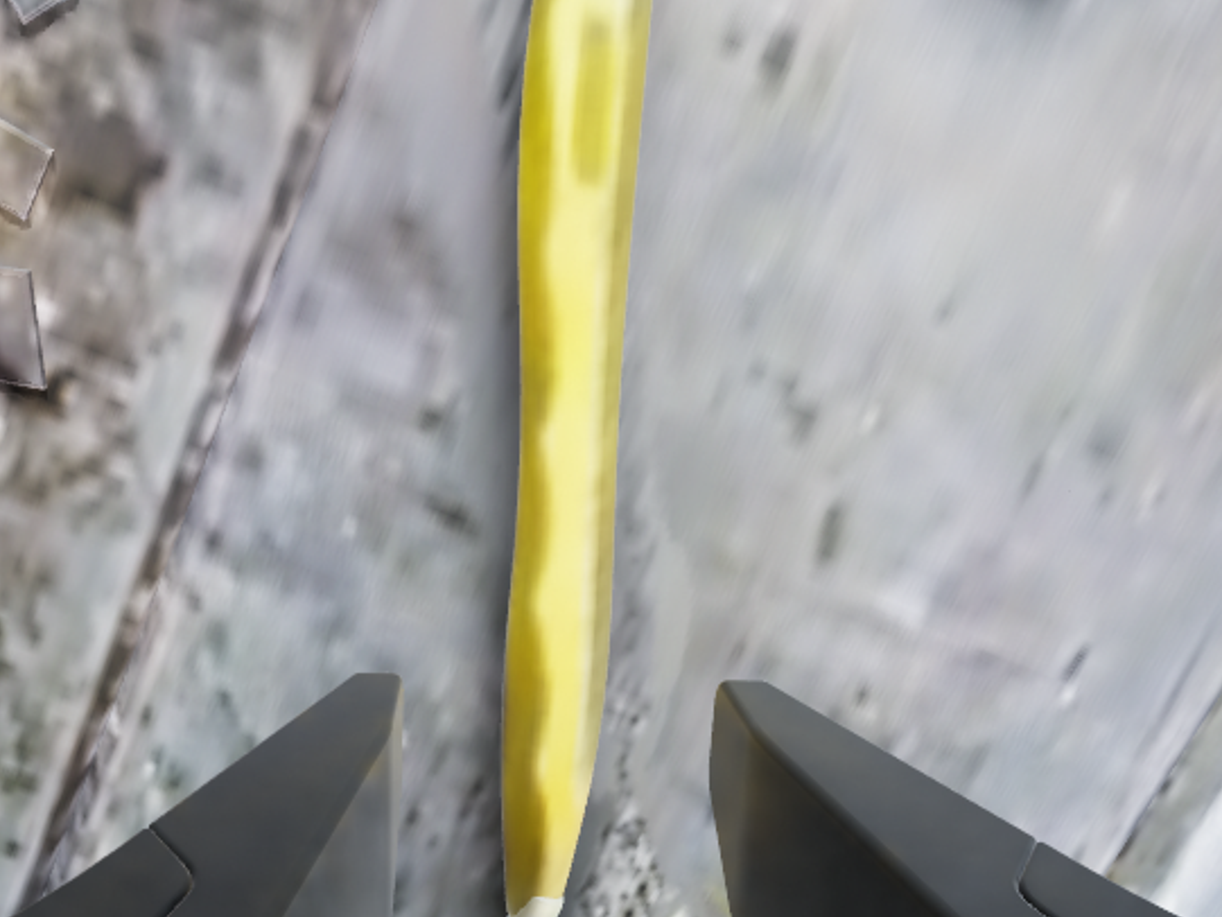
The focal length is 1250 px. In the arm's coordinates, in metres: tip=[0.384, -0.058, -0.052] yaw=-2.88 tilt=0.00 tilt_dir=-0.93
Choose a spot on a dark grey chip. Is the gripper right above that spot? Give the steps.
Dark grey chip: pixel (3, 344)
Where the gripper would land: (540, 587)
Offset right in the image ~ -0.061 m
Offset up in the image ~ 0.024 m
Image right, in the arm's axes = (cos(yaw), sin(yaw)) = (cos(-2.88), sin(-2.88)) = (-0.966, -0.259)
Image up, in the arm's axes = (-sin(yaw), cos(yaw)) = (0.259, -0.966)
Move = offset right * image right + offset up * image up = -0.061 * (-0.966, -0.259) + 0.024 * (0.259, -0.966) = (0.065, -0.007) m
Target = tip + move = (0.384, -0.058) + (0.065, -0.007) = (0.449, -0.065) m
Distance to move = sqrt(0.065**2 + (-0.007)**2) = 0.065 m
Lined up (within 0.02 m)? 0.065 >= 0.02, so no
